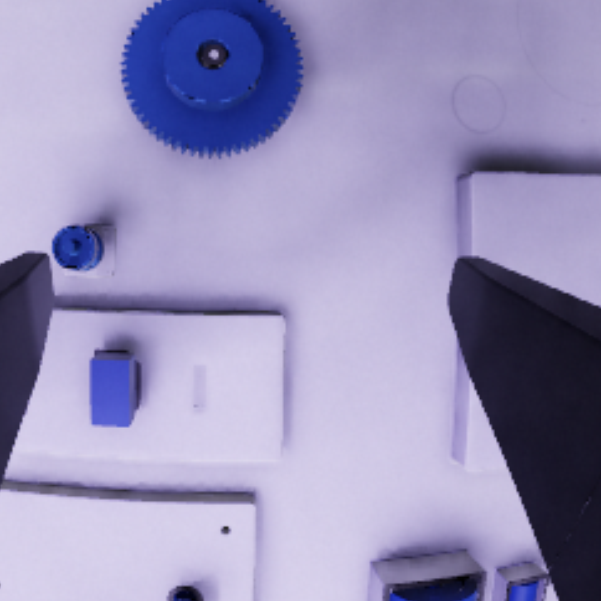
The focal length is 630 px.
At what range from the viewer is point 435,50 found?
0.720 ft

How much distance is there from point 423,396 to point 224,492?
78 millimetres

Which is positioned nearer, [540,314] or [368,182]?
[540,314]

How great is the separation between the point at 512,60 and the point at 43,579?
262mm

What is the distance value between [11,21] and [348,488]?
211 mm

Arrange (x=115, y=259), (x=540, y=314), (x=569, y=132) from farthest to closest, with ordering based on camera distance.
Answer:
1. (x=569, y=132)
2. (x=115, y=259)
3. (x=540, y=314)

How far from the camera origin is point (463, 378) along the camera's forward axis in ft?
0.716

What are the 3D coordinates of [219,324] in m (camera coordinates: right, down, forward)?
(-0.026, 0.008, 0.203)

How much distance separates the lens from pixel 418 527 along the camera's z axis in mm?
227

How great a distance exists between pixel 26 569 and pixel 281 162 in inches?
6.82

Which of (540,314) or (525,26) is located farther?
(525,26)

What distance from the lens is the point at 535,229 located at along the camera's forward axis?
0.214 meters

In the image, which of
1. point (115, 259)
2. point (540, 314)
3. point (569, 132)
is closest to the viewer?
point (540, 314)

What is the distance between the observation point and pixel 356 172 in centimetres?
21.7

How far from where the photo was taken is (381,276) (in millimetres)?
220

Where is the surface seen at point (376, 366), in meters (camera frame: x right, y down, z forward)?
(0.027, 0.024, 0.221)

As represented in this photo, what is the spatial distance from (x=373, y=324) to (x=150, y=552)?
112 mm

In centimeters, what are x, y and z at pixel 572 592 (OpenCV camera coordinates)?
(3.9, 4.3, 7.9)

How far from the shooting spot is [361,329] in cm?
22.0

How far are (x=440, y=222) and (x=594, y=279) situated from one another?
2.51 inches

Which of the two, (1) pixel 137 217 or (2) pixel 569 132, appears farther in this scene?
(2) pixel 569 132

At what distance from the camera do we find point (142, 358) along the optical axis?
0.200m

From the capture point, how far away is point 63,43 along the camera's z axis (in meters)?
0.199
